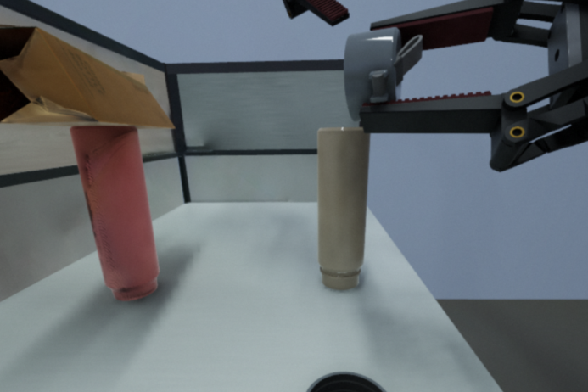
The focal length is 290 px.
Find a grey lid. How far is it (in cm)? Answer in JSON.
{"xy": [367, 52], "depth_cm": 17.2}
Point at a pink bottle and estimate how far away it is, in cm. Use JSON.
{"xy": [126, 210], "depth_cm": 30.5}
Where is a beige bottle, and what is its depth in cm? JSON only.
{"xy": [338, 259], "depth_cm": 33.4}
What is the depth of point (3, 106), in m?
0.217
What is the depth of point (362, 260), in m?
0.349
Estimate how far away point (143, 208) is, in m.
0.322
